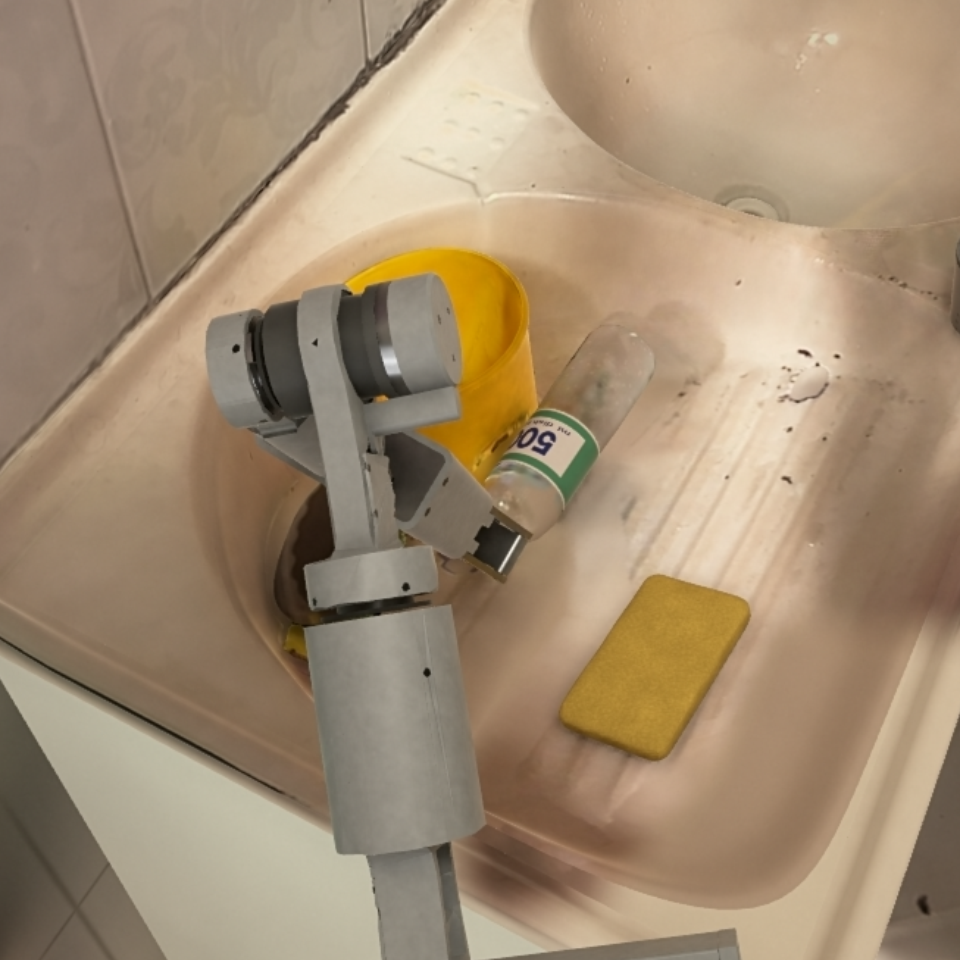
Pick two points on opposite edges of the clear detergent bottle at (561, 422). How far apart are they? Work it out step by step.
Real size ≈ 5.2 cm
Opposite edges: (538, 406), (601, 451)
Size in pixels = sqrt((601 - 538)^2 + (451 - 406)^2) = 77 px
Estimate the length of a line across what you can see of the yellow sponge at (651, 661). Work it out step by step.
Real size ≈ 7.1 cm
Opposite edges: (607, 634), (705, 694)
Size in pixels = sqrt((705 - 607)^2 + (694 - 634)^2) = 115 px
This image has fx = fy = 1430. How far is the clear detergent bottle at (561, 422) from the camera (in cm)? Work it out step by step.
Depth = focal length * real size / size in pixels = 1430 * 5.2 / 77 = 96.6 cm
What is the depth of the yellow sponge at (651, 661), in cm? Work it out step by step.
Depth = focal length * real size / size in pixels = 1430 * 7.1 / 115 = 88.3 cm
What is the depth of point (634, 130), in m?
1.33
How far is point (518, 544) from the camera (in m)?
0.81
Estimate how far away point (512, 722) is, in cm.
84.9
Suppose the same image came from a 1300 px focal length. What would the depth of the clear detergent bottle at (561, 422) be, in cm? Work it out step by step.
Depth = focal length * real size / size in pixels = 1300 * 5.2 / 77 = 87.8 cm
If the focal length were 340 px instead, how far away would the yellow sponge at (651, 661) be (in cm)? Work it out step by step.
Depth = focal length * real size / size in pixels = 340 * 7.1 / 115 = 21.0 cm
